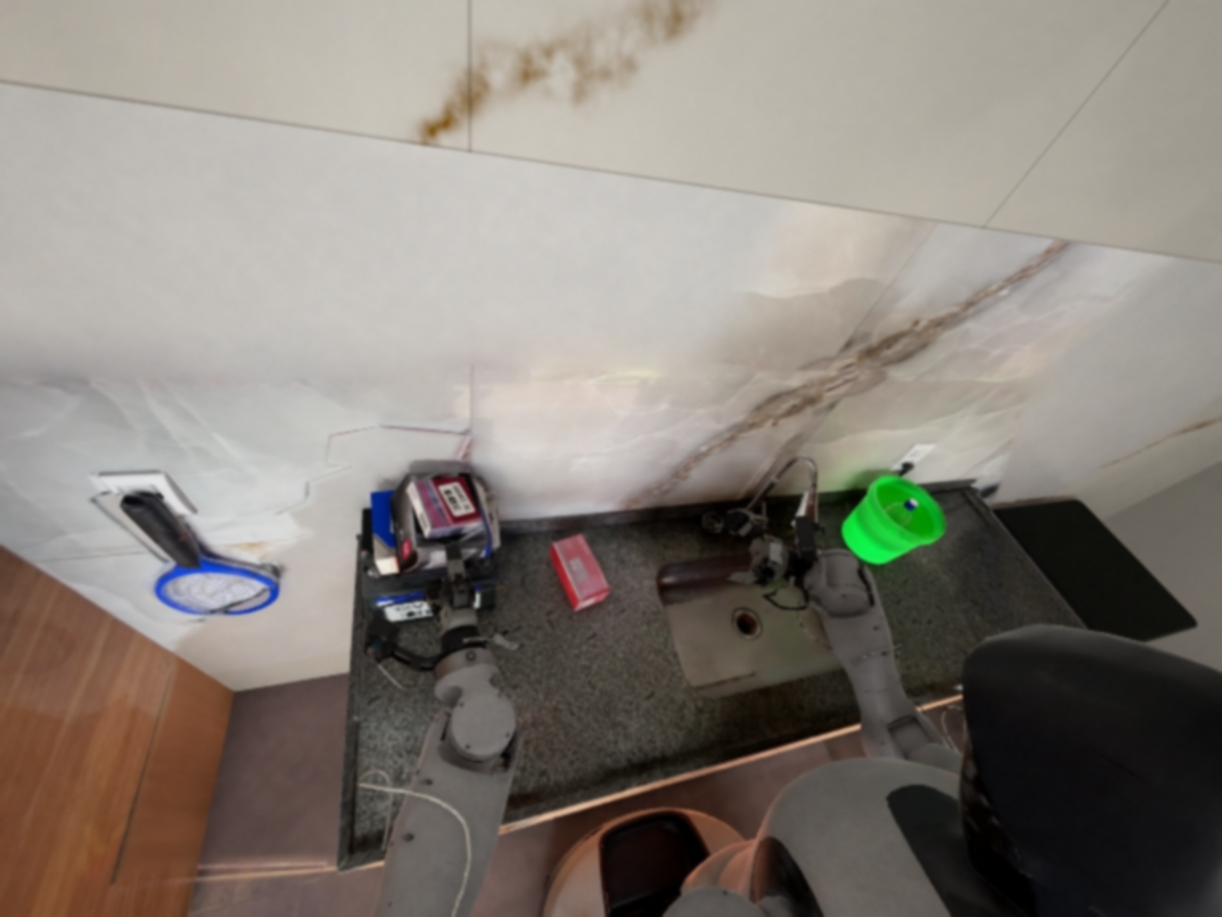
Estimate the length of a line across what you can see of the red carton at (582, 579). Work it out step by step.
Physical size ~ 14.9 cm
Edges: (564, 538), (593, 603)
Apparent size = sqrt((593 - 564)**2 + (603 - 538)**2) = 71 px
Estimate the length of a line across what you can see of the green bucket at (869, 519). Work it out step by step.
Physical size ~ 23.8 cm
Edges: (860, 557), (925, 491)
Apparent size = sqrt((925 - 860)**2 + (557 - 491)**2) = 93 px
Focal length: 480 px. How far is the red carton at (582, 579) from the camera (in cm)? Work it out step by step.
Depth = focal length * physical size / apparent size = 480 * 14.9 / 71 = 100.7 cm
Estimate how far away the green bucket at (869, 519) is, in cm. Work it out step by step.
Depth = focal length * physical size / apparent size = 480 * 23.8 / 93 = 122.8 cm
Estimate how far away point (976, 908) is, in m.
0.396
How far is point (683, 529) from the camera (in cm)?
121.5
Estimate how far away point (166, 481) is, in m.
0.723
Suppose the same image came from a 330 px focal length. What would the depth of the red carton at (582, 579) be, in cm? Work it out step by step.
Depth = focal length * physical size / apparent size = 330 * 14.9 / 71 = 69.3 cm
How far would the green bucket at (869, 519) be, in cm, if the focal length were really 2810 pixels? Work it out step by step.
Depth = focal length * physical size / apparent size = 2810 * 23.8 / 93 = 719.1 cm
